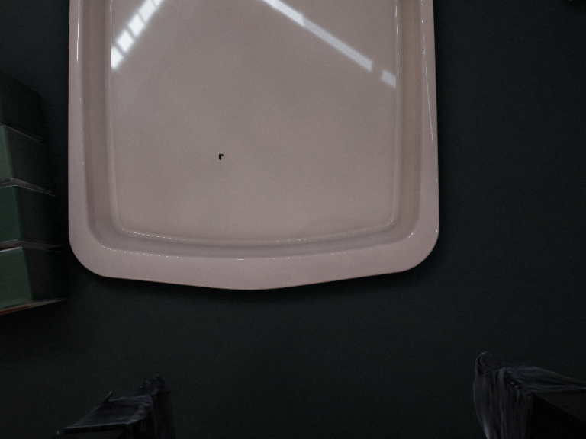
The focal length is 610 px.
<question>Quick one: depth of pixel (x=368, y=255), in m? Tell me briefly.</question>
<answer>The estimated depth of pixel (x=368, y=255) from the camera is 0.240 m.</answer>
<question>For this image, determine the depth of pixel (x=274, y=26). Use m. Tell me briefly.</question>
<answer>Pixel (x=274, y=26) is at a depth of 0.260 m.</answer>
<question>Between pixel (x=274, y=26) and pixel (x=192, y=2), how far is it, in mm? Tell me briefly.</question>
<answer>In the real scene, pixel (x=192, y=2) and pixel (x=274, y=26) are separated by 37 mm, point to point.</answer>
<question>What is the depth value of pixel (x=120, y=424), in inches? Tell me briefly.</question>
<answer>The depth of pixel (x=120, y=424) is 4.2 in.</answer>
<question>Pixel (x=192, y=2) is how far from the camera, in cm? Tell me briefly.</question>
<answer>The depth of pixel (x=192, y=2) is 26.3 cm.</answer>
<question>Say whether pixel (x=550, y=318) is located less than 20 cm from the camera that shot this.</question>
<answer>No</answer>
